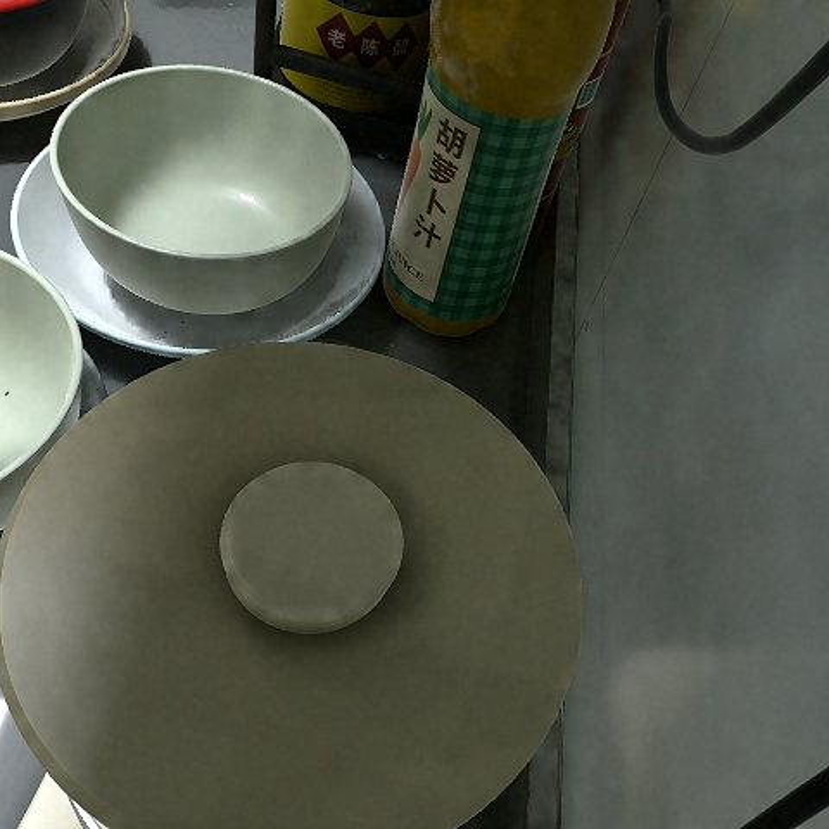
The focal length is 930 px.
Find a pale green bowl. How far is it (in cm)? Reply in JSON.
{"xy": [201, 164], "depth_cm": 55.4}
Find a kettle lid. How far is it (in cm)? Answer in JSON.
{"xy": [425, 626], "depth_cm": 23.5}
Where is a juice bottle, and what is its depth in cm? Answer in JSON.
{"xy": [477, 116], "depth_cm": 42.9}
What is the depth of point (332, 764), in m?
0.211
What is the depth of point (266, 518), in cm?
22.8
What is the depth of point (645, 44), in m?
0.487
